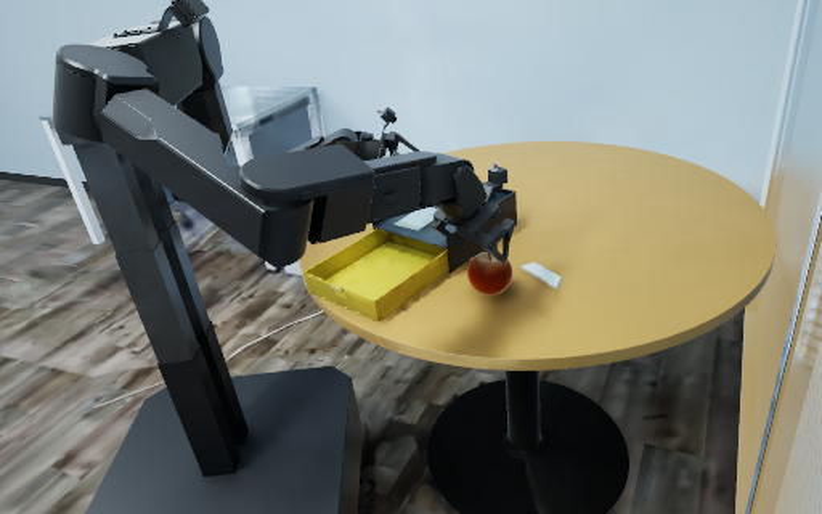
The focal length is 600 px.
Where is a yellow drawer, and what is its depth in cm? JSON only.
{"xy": [370, 281], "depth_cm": 117.8}
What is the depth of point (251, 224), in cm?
69.5
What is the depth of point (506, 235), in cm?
99.0
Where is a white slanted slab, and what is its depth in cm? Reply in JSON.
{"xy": [530, 269], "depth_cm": 114.7}
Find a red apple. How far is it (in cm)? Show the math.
Location: (480, 267)
Edge pixels: (468, 266), (510, 283)
Span in the image = √((510 - 468)² + (283 - 266)²) = 45 px
True span ≈ 8.0 cm
Depth = focal length × true span / span in the image = 600 × 8.0 / 45 = 106.7 cm
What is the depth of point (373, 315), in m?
1.060
